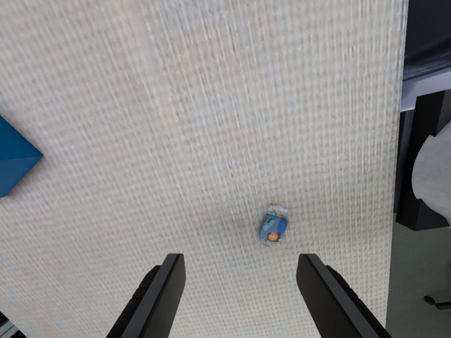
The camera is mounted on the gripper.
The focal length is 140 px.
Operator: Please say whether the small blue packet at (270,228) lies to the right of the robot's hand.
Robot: yes
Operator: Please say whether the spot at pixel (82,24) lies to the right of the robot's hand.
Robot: no
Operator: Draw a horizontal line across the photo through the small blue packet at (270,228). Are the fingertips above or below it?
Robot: below
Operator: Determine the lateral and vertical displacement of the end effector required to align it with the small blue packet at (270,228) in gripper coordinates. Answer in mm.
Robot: 52 millimetres to the right, 56 millimetres down
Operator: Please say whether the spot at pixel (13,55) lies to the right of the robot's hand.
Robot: no
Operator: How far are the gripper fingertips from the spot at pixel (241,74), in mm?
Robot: 187 millimetres
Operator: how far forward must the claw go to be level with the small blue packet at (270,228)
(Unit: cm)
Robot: 11.7 centimetres
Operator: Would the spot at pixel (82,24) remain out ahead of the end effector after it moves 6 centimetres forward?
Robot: yes
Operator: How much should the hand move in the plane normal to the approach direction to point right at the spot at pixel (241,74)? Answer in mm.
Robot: 6 millimetres to the right, 137 millimetres up
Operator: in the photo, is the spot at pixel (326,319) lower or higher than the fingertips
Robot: lower
